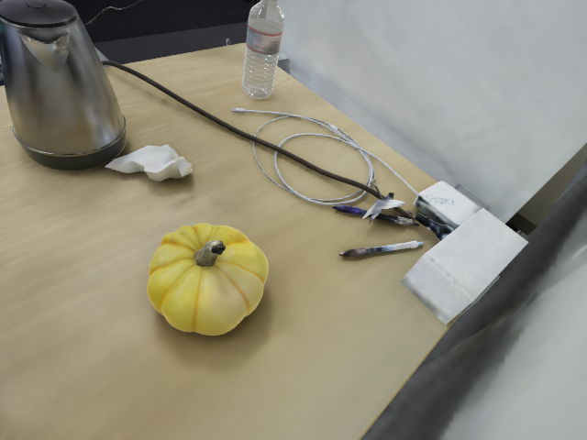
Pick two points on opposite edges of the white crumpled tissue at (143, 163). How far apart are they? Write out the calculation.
Real size ~ 11.7 cm
Edge pixels: (104, 166), (186, 161)
Size in the image = sqrt((186 - 104)**2 + (166 - 161)**2) = 82 px
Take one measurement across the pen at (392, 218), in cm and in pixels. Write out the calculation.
Real size ~ 7.1 cm
Edge pixels: (377, 215), (419, 224)
Size in the image = sqrt((419 - 377)**2 + (224 - 215)**2) = 43 px
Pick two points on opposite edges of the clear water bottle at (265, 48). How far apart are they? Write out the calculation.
Real size ~ 6.2 cm
Edge pixels: (245, 47), (279, 50)
Size in the image = sqrt((279 - 245)**2 + (50 - 47)**2) = 34 px
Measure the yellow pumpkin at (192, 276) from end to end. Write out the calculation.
Real size ~ 12.1 cm
Edge pixels: (148, 269), (263, 287)
Size in the image = sqrt((263 - 148)**2 + (287 - 269)**2) = 116 px
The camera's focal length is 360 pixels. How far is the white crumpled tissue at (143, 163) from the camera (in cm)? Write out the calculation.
Distance from the camera = focal length * real size / size in the image = 360 * 11.7 / 82 = 51.4 cm
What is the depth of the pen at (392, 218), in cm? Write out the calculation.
Distance from the camera = focal length * real size / size in the image = 360 * 7.1 / 43 = 59.4 cm
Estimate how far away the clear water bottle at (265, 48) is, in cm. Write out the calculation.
Distance from the camera = focal length * real size / size in the image = 360 * 6.2 / 34 = 65.6 cm
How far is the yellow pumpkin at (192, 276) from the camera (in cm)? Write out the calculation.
Distance from the camera = focal length * real size / size in the image = 360 * 12.1 / 116 = 37.6 cm
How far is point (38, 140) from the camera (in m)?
0.461
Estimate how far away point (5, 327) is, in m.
0.356
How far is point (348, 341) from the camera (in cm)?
42.0
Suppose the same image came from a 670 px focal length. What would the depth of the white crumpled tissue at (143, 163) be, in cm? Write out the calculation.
Distance from the camera = focal length * real size / size in the image = 670 * 11.7 / 82 = 95.6 cm
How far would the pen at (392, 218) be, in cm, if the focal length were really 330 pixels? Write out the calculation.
Distance from the camera = focal length * real size / size in the image = 330 * 7.1 / 43 = 54.5 cm
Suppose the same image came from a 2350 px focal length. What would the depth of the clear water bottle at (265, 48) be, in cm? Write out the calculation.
Distance from the camera = focal length * real size / size in the image = 2350 * 6.2 / 34 = 428.5 cm
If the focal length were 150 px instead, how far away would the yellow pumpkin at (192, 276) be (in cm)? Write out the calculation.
Distance from the camera = focal length * real size / size in the image = 150 * 12.1 / 116 = 15.6 cm
